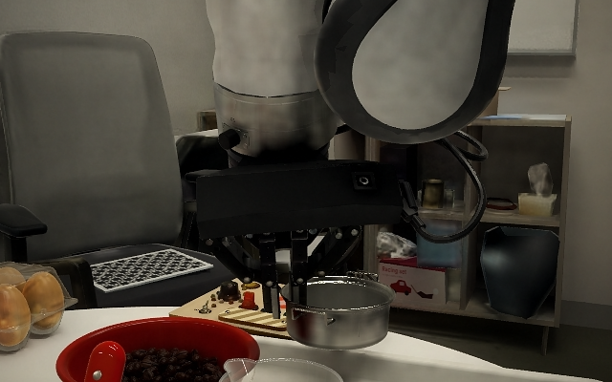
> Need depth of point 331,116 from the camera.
0.51 meters
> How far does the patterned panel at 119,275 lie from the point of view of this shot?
1.78 meters
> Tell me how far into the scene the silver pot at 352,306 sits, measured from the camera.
0.68 meters
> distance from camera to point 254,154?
0.50 meters
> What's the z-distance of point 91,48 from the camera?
2.02 meters
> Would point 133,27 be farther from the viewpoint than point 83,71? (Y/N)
Y
